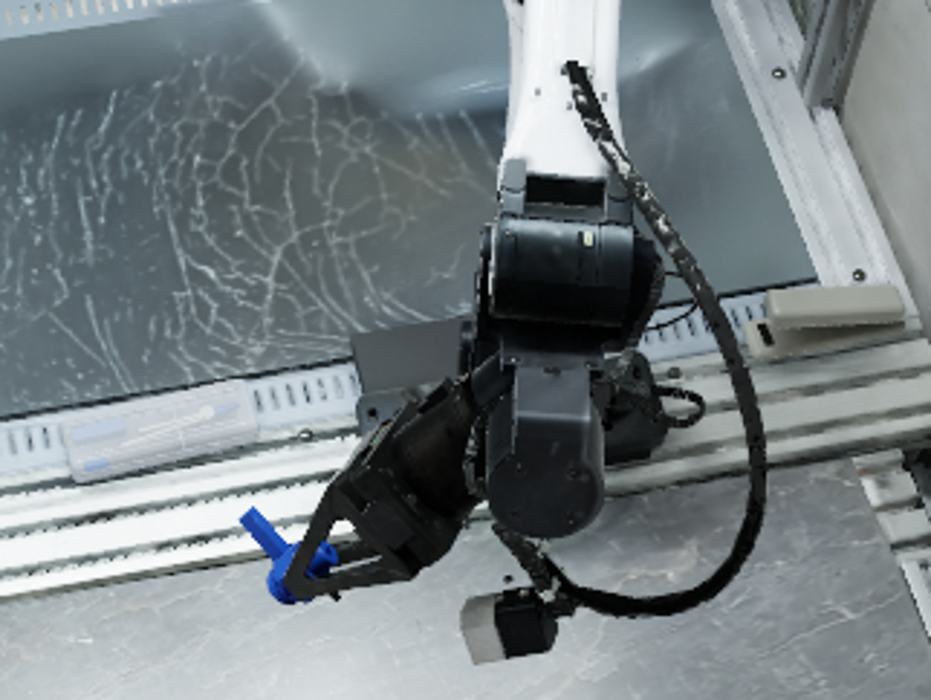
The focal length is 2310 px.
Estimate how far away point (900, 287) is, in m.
1.632
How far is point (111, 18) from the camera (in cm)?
170.2
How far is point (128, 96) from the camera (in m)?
1.666
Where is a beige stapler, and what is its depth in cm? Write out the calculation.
Position in the image: (802, 310)
Edge pixels: (743, 330), (901, 298)
Span in the image = √((901 - 743)² + (330 - 298)²) = 161 px
Real span ≈ 11.1 cm
Distance from the camera = focal length × real span / span in the image = 2310 × 11.1 / 161 = 159.3 cm
